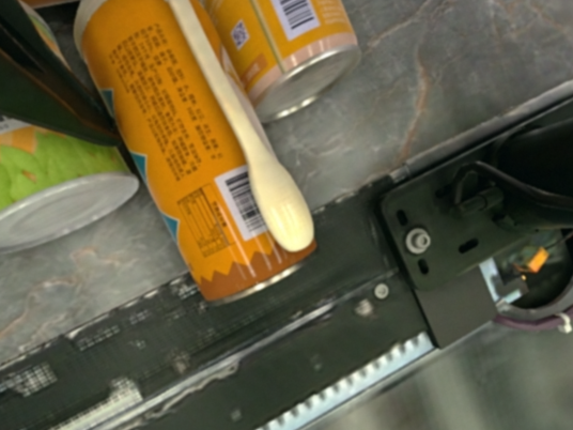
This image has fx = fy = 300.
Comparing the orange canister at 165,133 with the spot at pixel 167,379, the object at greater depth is the spot at pixel 167,379.
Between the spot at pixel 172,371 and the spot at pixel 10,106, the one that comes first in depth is the spot at pixel 10,106.
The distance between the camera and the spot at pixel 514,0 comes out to 26.7 cm.
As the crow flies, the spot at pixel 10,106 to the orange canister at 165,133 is 5.2 cm.
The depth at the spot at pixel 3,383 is 14.7 cm.
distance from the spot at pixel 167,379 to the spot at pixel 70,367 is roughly 5.8 cm
